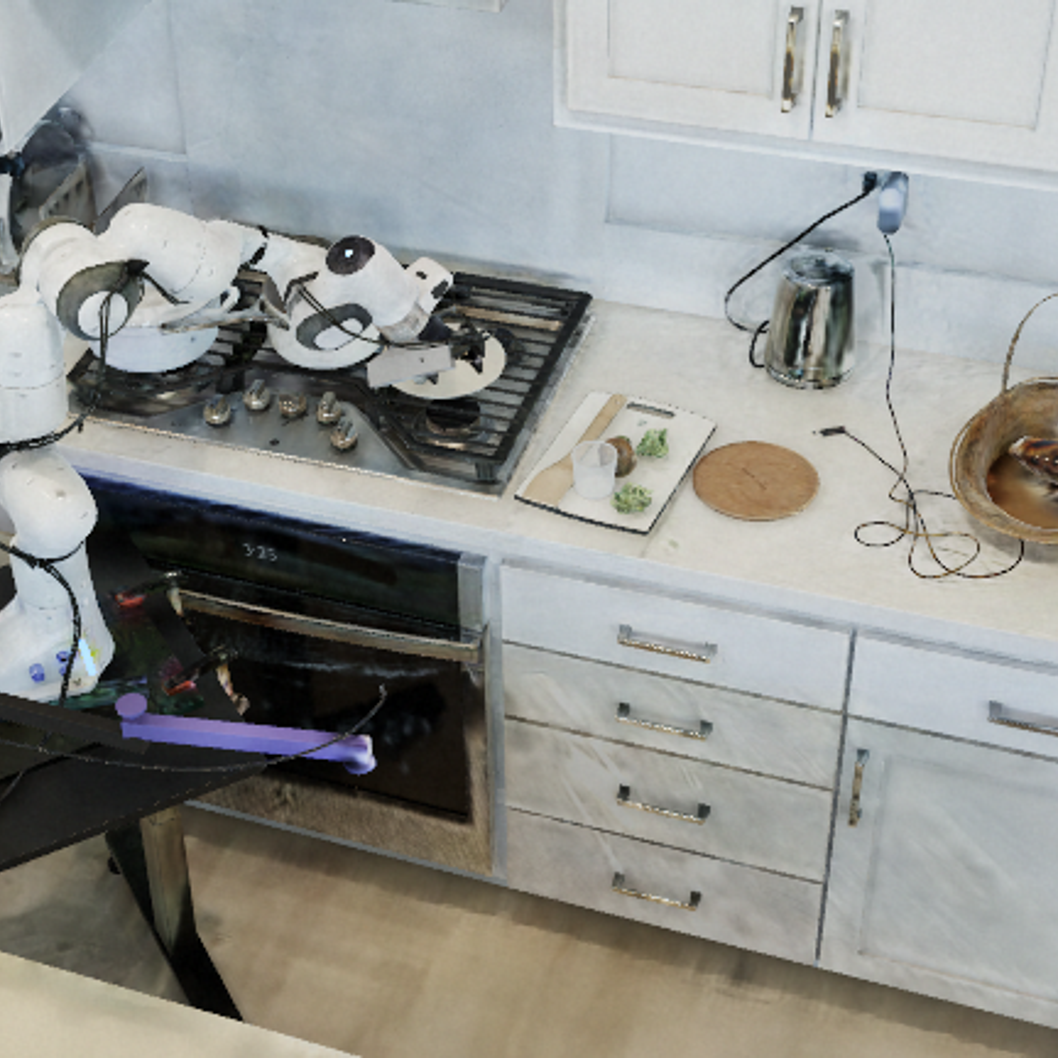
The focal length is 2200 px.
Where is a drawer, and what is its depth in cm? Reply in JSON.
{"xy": [804, 660], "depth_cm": 322.8}
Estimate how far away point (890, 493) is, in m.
3.235
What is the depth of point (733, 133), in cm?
311.0
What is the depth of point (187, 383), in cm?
355.6
